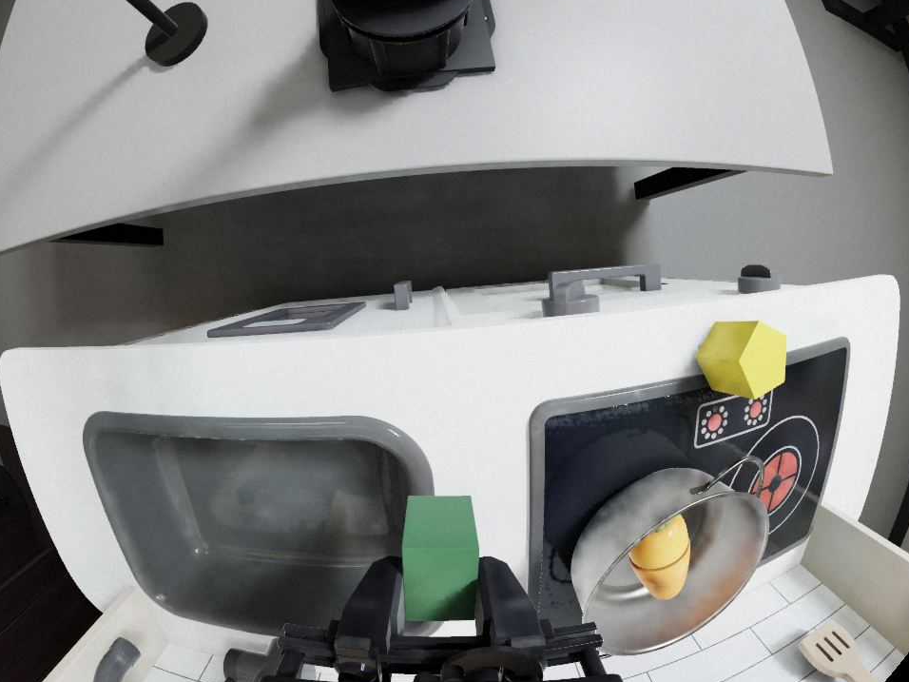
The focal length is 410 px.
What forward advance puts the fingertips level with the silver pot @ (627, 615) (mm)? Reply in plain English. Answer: Approximately 55 mm.
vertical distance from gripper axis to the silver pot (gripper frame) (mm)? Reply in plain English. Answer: It's 100 mm down.
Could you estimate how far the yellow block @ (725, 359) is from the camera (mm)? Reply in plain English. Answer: Roughly 171 mm from the viewpoint.
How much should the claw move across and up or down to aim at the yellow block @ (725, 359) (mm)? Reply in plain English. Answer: About 145 mm right and 76 mm up.
